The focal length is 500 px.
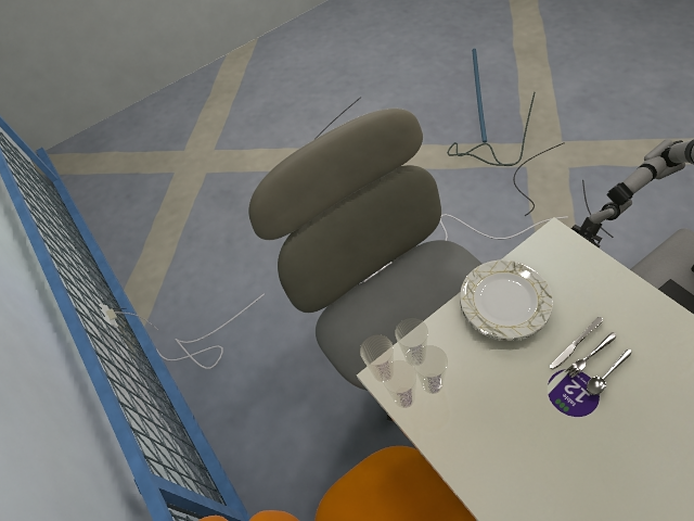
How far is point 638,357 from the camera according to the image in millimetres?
1266

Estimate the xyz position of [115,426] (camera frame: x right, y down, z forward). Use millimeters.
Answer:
(-635, 455, 1417)

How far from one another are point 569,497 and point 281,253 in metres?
1.037

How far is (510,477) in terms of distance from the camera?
1166 millimetres

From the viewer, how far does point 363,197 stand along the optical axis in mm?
1682

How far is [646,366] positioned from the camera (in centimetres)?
125.0

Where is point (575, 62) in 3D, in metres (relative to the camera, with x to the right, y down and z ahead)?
(1.437, -1.246, 3.084)

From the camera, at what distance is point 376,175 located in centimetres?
165.1

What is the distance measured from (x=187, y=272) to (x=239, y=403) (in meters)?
0.811

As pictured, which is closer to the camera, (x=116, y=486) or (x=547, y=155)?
(x=116, y=486)

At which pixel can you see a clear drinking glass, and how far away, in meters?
(436,360), 1.279 meters

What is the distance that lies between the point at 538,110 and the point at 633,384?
2.095 metres

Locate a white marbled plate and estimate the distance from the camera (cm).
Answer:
[490,304], 140.2 cm

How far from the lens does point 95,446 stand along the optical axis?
4.644 ft

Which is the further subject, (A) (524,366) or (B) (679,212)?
(B) (679,212)

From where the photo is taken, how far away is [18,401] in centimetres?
120.7

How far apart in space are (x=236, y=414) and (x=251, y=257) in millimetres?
822

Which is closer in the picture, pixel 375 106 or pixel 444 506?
pixel 444 506

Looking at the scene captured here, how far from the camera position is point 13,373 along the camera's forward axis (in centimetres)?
127.1
